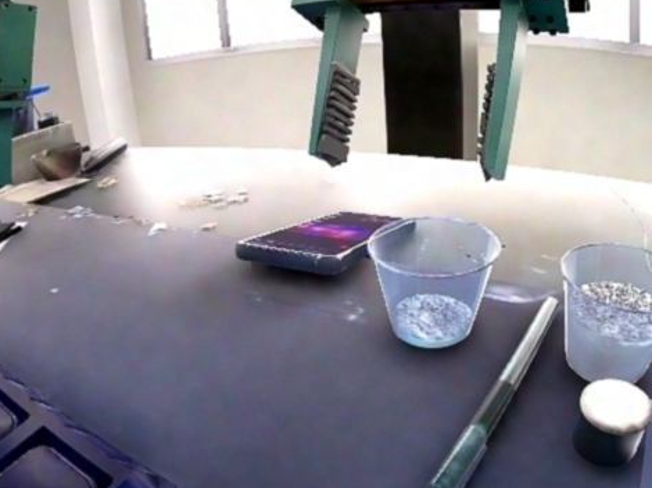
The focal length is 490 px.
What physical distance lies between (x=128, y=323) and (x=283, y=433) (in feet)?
0.455

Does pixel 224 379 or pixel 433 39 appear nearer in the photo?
pixel 224 379

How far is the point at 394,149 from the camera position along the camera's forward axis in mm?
842

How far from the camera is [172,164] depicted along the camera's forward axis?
0.765 m

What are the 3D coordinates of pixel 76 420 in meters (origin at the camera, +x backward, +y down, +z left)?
(-0.201, 0.082, 0.119)

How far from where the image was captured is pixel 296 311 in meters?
0.277

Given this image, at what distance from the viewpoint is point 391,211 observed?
1.579 ft

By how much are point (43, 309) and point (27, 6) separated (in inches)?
11.64

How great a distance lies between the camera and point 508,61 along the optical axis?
6.98 inches

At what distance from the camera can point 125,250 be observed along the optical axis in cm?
38.5

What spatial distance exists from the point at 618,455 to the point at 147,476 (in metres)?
0.177

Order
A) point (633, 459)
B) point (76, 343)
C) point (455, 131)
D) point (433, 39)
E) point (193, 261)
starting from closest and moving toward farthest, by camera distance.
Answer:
point (633, 459)
point (76, 343)
point (193, 261)
point (433, 39)
point (455, 131)

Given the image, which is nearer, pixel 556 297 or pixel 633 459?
pixel 633 459

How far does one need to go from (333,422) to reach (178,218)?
0.379 meters

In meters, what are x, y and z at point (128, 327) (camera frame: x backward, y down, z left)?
(-0.274, 0.049, 0.119)

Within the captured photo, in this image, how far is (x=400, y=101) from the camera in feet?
2.629

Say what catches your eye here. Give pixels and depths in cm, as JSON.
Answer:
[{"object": "black smartphone", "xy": [346, 247], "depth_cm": 31.6}]

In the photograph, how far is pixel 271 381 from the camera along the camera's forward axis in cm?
22.2
